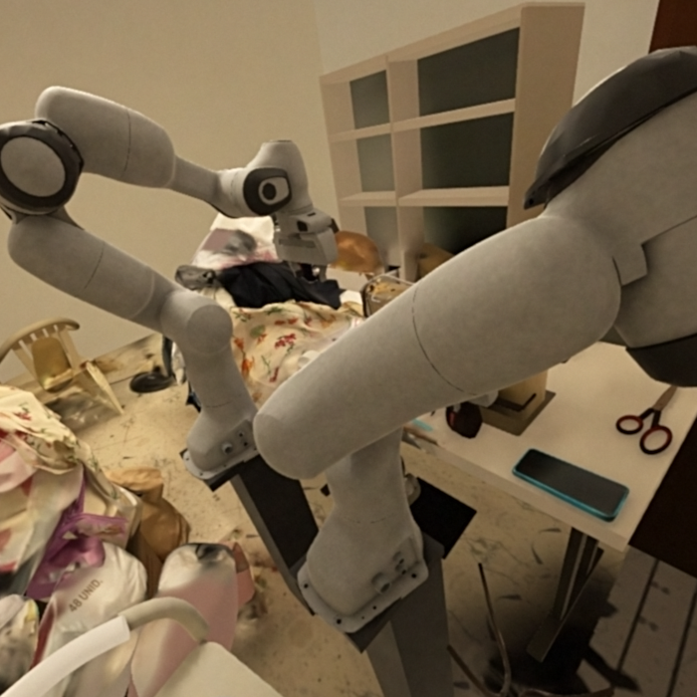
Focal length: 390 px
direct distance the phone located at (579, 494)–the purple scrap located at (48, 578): 1310mm.
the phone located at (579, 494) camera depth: 669mm.
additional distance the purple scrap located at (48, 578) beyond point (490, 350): 695mm.
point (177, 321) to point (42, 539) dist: 775mm.
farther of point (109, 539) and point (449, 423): Point (109, 539).
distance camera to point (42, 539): 934mm.
